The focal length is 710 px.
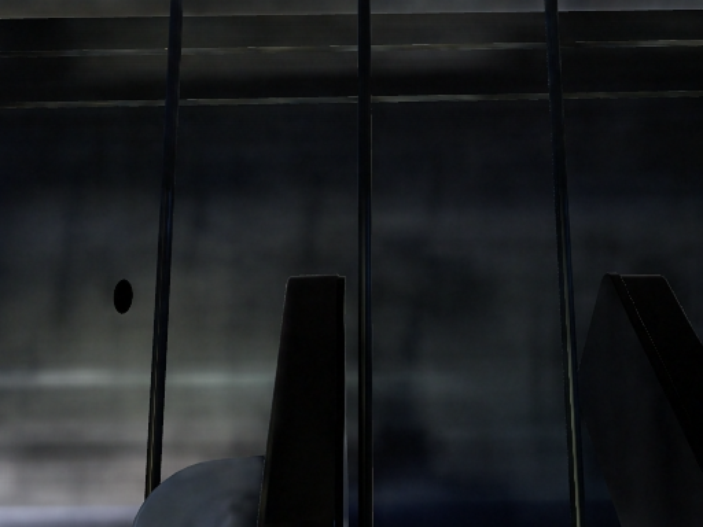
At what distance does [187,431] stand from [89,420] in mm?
19

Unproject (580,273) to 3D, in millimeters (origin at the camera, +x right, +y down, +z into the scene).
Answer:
(47, 2, 145)

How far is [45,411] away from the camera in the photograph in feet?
0.458

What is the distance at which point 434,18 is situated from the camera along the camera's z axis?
6.13 inches

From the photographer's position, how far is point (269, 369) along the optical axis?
141 millimetres

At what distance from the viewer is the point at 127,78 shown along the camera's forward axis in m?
0.153

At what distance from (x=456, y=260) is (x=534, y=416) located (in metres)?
0.035

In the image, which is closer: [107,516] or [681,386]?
[681,386]

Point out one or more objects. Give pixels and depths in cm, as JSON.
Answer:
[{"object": "wire rack", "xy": [567, 319], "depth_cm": 8.3}]

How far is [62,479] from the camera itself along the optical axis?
137mm

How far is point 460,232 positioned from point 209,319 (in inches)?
2.15

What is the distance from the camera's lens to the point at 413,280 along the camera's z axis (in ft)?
0.474

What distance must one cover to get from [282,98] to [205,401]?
0.208ft

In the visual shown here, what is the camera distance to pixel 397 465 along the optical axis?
5.42 inches

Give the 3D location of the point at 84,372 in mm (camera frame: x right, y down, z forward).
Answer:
(-53, 22, 141)

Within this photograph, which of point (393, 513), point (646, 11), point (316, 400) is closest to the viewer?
point (316, 400)

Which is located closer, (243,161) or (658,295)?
(658,295)

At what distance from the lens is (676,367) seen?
0.242ft
